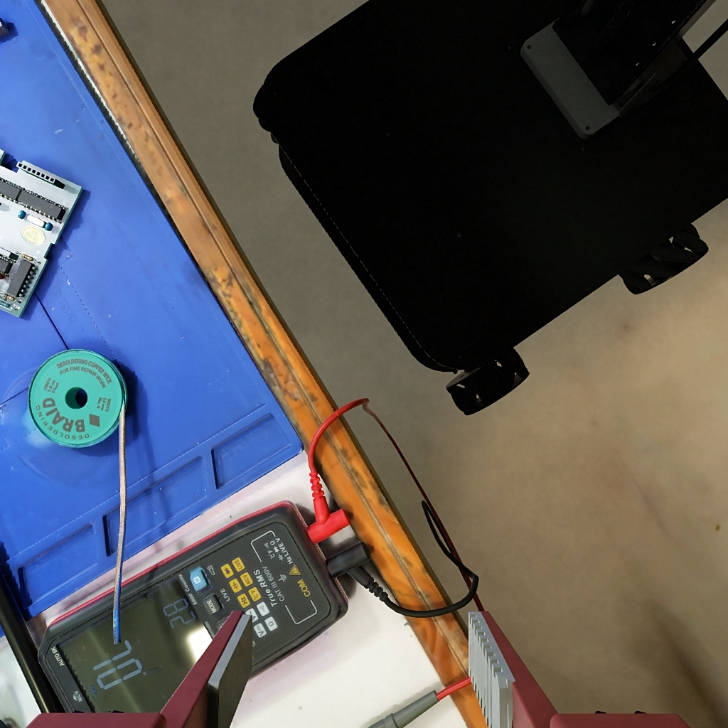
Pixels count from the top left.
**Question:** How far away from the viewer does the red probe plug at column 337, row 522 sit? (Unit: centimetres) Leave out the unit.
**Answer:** 26.7

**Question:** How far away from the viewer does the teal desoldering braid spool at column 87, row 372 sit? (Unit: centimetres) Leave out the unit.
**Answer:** 27.0

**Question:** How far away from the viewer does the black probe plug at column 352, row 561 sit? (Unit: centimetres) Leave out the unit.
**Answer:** 26.6

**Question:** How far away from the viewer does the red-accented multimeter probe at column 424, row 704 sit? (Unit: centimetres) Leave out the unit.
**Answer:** 26.9

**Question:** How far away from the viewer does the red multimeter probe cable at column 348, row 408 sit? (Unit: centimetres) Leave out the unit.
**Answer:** 27.7

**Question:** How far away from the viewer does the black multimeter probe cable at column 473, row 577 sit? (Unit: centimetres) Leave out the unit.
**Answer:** 29.5

